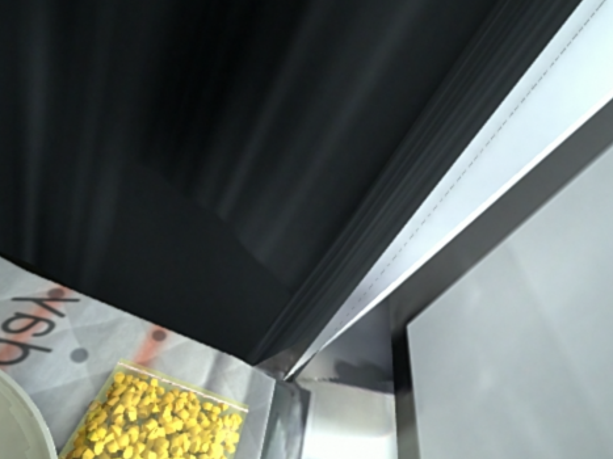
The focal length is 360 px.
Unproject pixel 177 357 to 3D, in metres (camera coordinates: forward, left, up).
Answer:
(0.250, 0.086, -0.087)

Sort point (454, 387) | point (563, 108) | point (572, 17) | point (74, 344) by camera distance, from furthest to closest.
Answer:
point (454, 387)
point (74, 344)
point (563, 108)
point (572, 17)

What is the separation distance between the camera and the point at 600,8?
0.14 metres

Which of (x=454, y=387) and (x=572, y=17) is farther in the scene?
(x=454, y=387)

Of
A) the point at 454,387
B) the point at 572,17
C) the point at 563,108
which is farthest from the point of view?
the point at 454,387

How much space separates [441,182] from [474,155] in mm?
21

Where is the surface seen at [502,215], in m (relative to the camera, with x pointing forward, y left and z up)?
(0.319, -0.180, 0.012)

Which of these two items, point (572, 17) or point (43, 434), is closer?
point (572, 17)

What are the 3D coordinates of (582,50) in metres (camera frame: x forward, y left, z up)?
(0.153, -0.122, 0.079)

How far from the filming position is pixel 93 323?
0.24 m

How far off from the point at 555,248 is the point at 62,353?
32.9cm

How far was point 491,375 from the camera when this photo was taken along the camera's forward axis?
0.818ft

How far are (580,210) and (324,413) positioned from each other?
250 mm

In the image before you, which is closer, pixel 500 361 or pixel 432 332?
pixel 500 361

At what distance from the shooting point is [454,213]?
0.20 meters

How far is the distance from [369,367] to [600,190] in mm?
246

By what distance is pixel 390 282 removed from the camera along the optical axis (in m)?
0.24

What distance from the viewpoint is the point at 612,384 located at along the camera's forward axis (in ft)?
0.58

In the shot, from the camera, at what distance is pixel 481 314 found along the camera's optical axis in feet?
0.94

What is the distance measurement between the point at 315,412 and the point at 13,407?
0.657ft

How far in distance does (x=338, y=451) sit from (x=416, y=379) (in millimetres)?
95

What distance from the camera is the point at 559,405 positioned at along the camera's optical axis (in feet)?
0.64

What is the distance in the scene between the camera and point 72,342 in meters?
0.23
